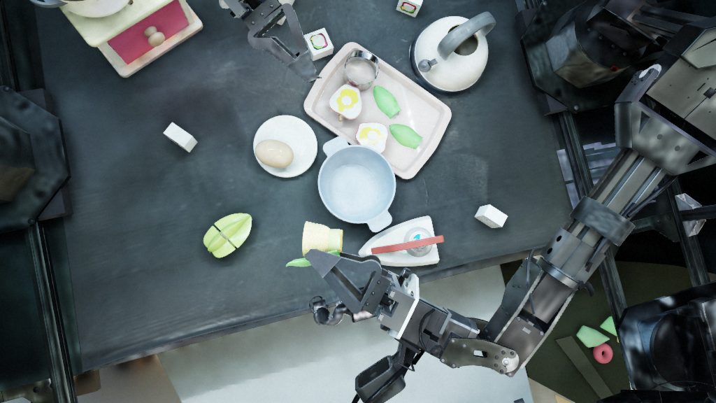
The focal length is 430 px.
check: width of the white kettle @ [441, 64] < 20 cm? Answer yes or no. yes
width check, the green toy @ [233, 222] vs 11 cm: is it wider
Answer yes or no. no
How far is the toy iron from where the picture was taken? 68 cm
Pick the nearer of the long board and the green toy @ [233, 222]. the green toy
